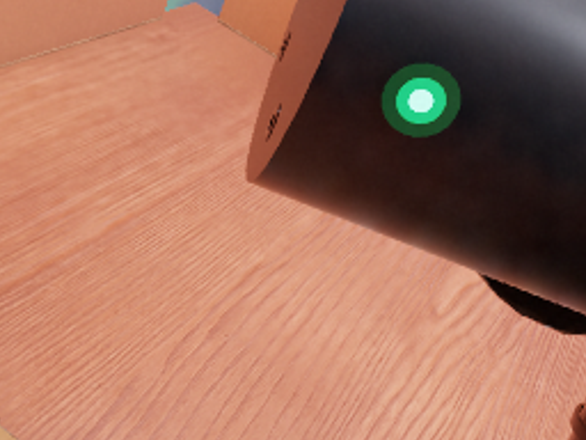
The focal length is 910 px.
At what distance from the camera does point (147,28) appear? Use centimeters. Round it. Just the number.
Answer: 88
What distance is point (145,285) from the camera at? Use centimeters. Round it. Just the number.
Answer: 58
Estimate depth: point (65,120). Use centimeters. Round it. Just the number.
Answer: 69
Could you work out the distance between point (371,28) and point (127,310)? Use centimeters. Round it. Just the number.
Answer: 47
Need to know the nearer one: point (371,28) or point (124,347).
Answer: point (371,28)
quick q: point (49,409) farther from cam than point (127,310)? Answer yes or no.
Answer: no
